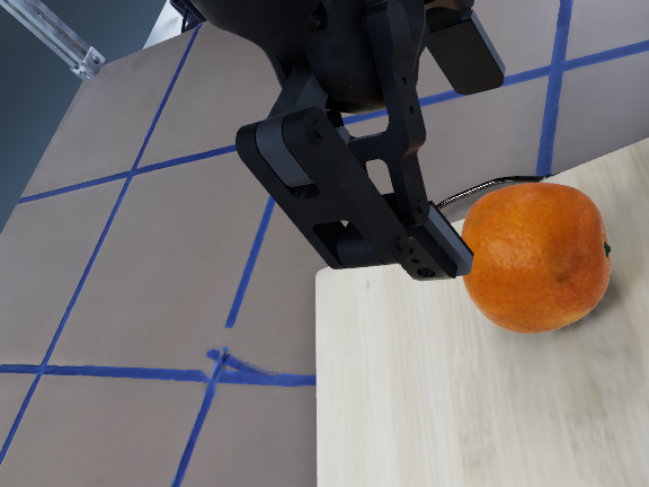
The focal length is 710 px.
Question: Compute the depth of the orange at 544,255 in camera coordinates.
Answer: 335 millimeters

Question: In the actual world, the orange at 544,255 is how far from the spot at pixel 322,105?
Answer: 175 millimeters

Question: What is the depth value of the spot at pixel 361,131?
Answer: 598 millimeters

Question: the depth at the spot at pixel 322,105?
Answer: 201 millimeters

